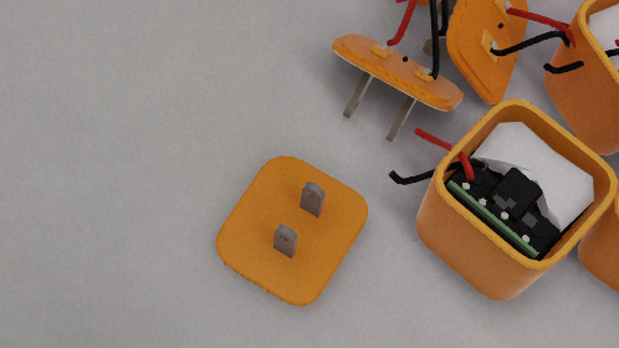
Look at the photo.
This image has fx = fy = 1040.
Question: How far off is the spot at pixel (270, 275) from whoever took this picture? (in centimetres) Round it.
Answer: approximately 25 centimetres

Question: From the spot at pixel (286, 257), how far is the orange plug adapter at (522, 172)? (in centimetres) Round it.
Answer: approximately 6 centimetres

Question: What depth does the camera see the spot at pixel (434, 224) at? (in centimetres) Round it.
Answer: approximately 25 centimetres

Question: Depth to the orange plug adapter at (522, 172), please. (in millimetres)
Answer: approximately 237 millimetres

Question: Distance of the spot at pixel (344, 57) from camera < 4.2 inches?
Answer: nope

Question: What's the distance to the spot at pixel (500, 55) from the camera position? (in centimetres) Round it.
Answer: approximately 27 centimetres

